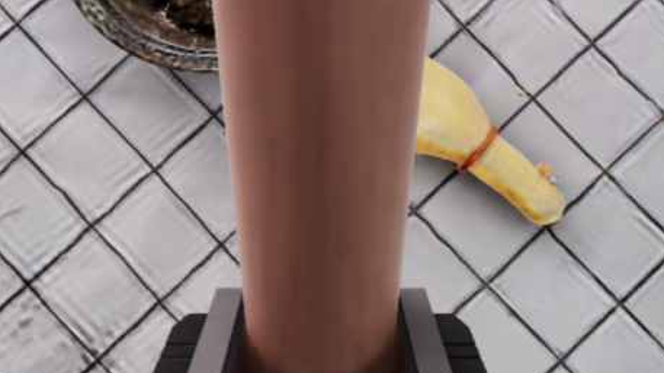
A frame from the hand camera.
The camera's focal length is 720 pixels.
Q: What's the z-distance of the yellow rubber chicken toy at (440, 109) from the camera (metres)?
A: Somewhere near 0.306 m.
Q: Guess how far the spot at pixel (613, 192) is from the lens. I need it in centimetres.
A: Estimated at 33.5 cm.
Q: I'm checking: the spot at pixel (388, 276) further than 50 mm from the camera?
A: Yep.
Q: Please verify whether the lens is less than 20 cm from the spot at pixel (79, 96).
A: Nope.
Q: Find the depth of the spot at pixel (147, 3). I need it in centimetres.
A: Around 33.0 cm.
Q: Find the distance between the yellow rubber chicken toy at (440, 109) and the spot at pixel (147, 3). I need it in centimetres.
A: Estimated: 14.3 cm.
